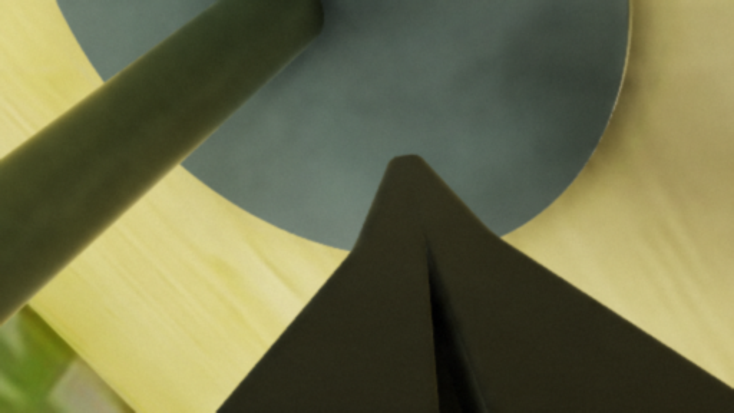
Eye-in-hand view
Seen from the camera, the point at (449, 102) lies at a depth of sixteen centimetres.
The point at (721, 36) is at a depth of thirteen centimetres.
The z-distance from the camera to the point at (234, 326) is twenty-seven centimetres.
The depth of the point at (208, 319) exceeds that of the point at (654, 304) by ten centimetres.
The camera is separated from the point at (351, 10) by sixteen centimetres.
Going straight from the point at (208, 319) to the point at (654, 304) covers sixteen centimetres.
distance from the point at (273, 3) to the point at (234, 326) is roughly fifteen centimetres
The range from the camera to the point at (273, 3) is fifteen centimetres.
